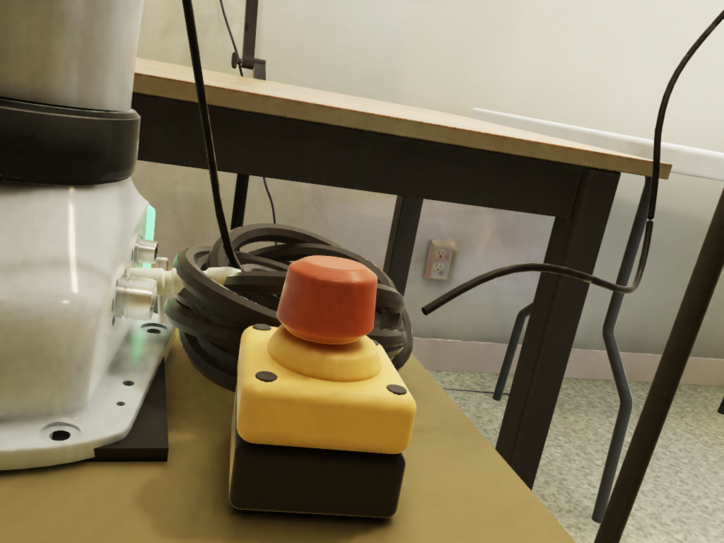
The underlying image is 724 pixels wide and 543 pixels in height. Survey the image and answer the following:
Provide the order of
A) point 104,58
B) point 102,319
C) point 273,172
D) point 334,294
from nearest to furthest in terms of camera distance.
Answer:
point 334,294 → point 102,319 → point 104,58 → point 273,172

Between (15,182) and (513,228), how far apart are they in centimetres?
168.5

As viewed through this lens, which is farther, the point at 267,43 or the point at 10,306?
the point at 267,43

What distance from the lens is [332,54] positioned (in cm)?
162.2

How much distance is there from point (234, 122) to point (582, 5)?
1.394m

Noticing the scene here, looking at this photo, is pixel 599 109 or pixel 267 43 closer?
pixel 267 43

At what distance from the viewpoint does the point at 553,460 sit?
1.565 meters

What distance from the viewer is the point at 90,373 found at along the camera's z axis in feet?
1.010

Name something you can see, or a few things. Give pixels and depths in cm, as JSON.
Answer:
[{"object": "emergency stop box", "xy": [282, 459], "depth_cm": 27.1}, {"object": "emergency stop button", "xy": [345, 291], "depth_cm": 27.7}]

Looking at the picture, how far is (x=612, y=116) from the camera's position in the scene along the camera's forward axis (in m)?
1.857

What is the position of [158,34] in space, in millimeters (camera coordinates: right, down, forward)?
(-466, -543, 1516)

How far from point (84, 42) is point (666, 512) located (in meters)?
1.506

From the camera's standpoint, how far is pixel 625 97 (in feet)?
6.068

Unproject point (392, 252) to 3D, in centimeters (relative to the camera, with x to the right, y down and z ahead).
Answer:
(6.6, -4.2, 142.7)

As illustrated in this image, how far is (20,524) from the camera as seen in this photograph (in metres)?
0.246

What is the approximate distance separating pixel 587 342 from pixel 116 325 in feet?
6.313

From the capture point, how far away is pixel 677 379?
616 mm

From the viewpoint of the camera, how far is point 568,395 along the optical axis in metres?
1.955
